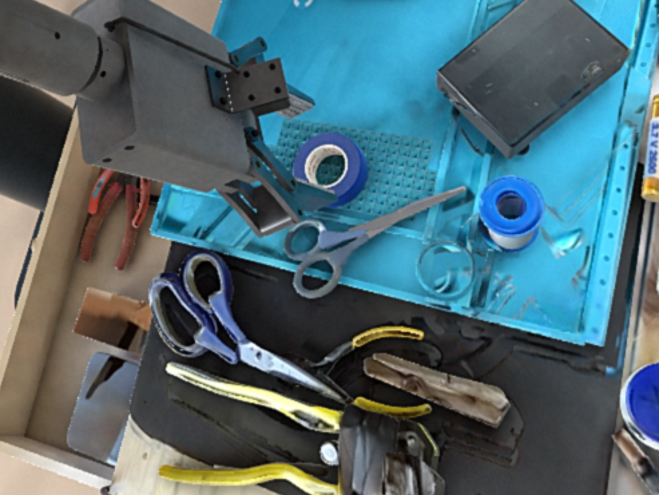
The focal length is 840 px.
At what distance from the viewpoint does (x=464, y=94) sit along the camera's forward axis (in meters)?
0.572

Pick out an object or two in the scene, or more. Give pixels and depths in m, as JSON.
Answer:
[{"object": "solder spool", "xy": [527, 195], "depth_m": 0.542}]

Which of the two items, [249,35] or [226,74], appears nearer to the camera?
[226,74]

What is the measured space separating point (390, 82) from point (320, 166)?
8.5 centimetres

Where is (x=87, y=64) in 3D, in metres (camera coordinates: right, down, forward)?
(-0.120, -0.090, 0.400)

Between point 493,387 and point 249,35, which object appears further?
point 249,35

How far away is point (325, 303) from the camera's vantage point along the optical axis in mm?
634

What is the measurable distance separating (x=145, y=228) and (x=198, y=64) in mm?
348

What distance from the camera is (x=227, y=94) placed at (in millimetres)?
485

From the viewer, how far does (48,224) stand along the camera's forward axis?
77.0 centimetres

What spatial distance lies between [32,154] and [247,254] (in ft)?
1.677

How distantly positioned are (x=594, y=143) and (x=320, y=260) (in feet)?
0.684

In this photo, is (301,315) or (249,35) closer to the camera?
(301,315)

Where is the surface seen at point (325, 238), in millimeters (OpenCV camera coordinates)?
(-4, -7, 627)

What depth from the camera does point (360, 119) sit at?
25.61 inches

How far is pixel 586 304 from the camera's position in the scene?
56.4 cm

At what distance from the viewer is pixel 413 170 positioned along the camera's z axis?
0.628 meters

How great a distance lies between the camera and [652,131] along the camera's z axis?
1.823 feet
